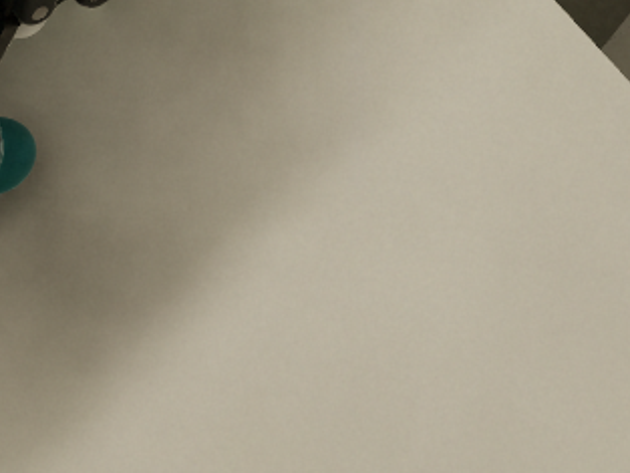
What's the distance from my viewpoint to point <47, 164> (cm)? ~27.0 cm
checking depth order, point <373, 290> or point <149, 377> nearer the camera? Point <149, 377>
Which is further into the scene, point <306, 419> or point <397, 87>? Point <397, 87>
